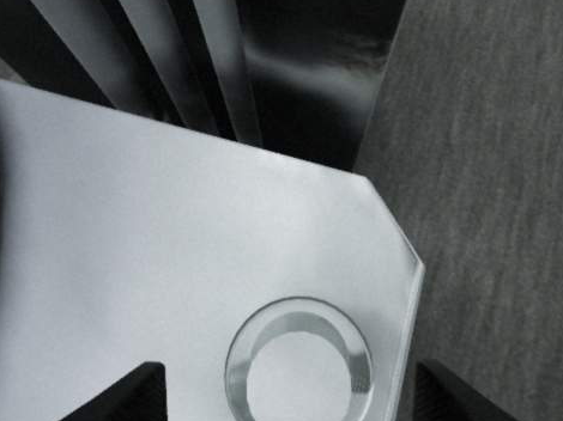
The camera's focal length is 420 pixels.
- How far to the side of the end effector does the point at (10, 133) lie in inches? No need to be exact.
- 9 in left
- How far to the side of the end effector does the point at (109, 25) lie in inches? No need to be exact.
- 6 in left
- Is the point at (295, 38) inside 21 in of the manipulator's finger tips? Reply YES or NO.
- YES
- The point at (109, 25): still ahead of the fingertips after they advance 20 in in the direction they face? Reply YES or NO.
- NO
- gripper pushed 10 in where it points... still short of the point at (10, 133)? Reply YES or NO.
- NO
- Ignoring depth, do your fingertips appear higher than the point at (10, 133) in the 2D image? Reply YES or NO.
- NO
